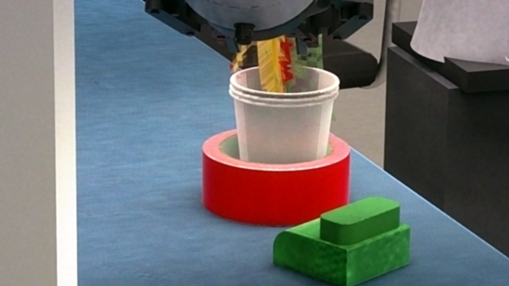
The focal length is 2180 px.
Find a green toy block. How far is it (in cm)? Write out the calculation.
Location: (373, 228)
Edge pixels: (289, 269), (403, 223)
Apparent size = √((403 - 289)² + (269 - 223)²) = 123 px
Actual size ≈ 7.9 cm
Depth = focal length · actual size / apparent size = 2180 · 7.9 / 123 = 140.0 cm
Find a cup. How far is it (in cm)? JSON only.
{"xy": [310, 99], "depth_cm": 145.7}
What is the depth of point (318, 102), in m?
1.46
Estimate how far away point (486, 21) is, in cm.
180.8
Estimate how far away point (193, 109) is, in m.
1.72
